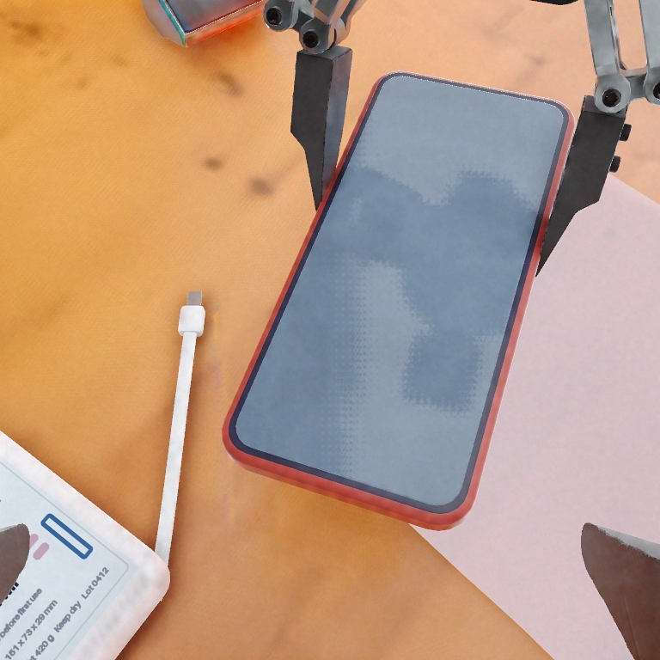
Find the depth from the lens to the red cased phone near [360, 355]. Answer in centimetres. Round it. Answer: 24 centimetres
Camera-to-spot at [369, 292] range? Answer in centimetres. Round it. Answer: 25 centimetres
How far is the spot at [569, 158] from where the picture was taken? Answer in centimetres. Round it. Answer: 23 centimetres
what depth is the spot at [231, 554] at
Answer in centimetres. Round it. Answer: 29 centimetres
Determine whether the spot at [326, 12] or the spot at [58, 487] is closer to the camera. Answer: The spot at [326, 12]
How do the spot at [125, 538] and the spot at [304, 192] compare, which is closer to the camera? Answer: The spot at [125, 538]
